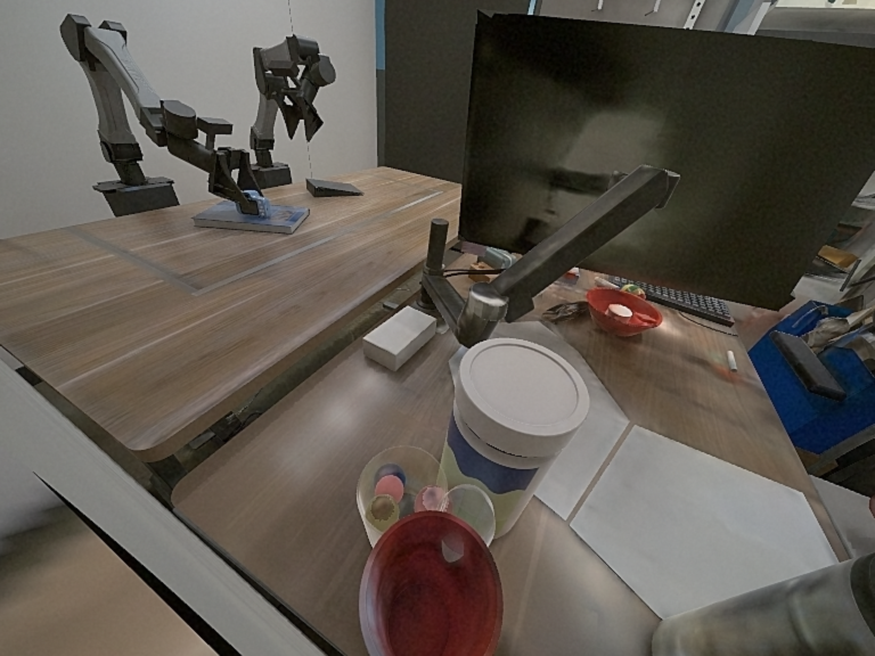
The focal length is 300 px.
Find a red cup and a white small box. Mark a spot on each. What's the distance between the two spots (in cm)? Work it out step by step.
Red cup: pixel (435, 597), depth ≈ 29.8 cm
White small box: pixel (390, 353), depth ≈ 51.5 cm
Gap across the image ≈ 23.6 cm
Depth gap = 51.5 − 29.8 = 21.7 cm
Total distance = √(gap across the image² + depth gap²) = √(23.6² + 21.7²) = 32.1 cm
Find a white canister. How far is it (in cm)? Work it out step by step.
Location: (493, 402)
Edges: (454, 398), (552, 465)
Size in pixels = √((552 − 454)² + (465 − 398)²) = 119 px
Real size ≈ 9.9 cm
Depth = focal length × real size / size in pixels = 300 × 9.9 / 119 = 25.0 cm
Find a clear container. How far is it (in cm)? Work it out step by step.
Location: (461, 503)
Edges: (448, 492), (495, 525)
Size in pixels = √((495 − 448)² + (525 − 492)²) = 57 px
Real size ≈ 4.7 cm
Depth = focal length × real size / size in pixels = 300 × 4.7 / 57 = 24.7 cm
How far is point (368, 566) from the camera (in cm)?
21.1
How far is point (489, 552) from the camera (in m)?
0.225
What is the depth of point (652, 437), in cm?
47.9
